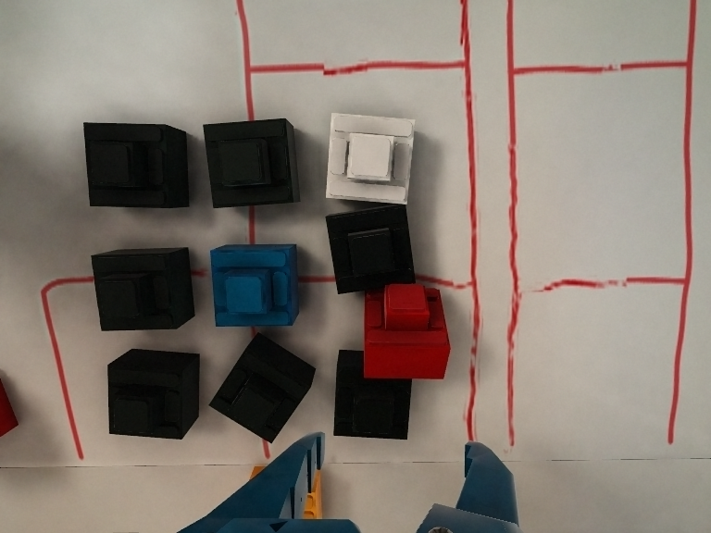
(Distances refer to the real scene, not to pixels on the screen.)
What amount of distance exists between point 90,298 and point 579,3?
245 millimetres

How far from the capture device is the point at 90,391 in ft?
0.661

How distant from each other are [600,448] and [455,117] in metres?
0.169

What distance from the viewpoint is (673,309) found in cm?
19.0

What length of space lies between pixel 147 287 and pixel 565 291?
0.178 meters

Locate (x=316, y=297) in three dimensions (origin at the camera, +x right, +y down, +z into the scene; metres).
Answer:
(-0.018, 0.014, 0.192)

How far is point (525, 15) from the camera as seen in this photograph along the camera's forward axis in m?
0.171

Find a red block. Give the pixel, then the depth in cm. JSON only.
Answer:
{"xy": [422, 346], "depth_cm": 15.7}

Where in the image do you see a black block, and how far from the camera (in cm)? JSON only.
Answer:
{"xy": [162, 396], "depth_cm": 17.9}

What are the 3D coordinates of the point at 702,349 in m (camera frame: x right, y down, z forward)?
(0.159, 0.038, 0.193)

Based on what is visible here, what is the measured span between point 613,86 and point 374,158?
4.30 inches

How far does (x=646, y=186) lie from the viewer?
182 millimetres

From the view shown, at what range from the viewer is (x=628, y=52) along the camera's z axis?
17.3cm

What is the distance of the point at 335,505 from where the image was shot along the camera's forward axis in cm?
21.0

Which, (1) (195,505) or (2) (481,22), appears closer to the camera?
(2) (481,22)

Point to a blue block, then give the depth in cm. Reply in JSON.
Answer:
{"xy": [268, 289], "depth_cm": 16.7}

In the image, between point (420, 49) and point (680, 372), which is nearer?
point (420, 49)

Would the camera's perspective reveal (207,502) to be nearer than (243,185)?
No

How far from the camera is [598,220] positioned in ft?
0.605

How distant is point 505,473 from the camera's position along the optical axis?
11.6 cm
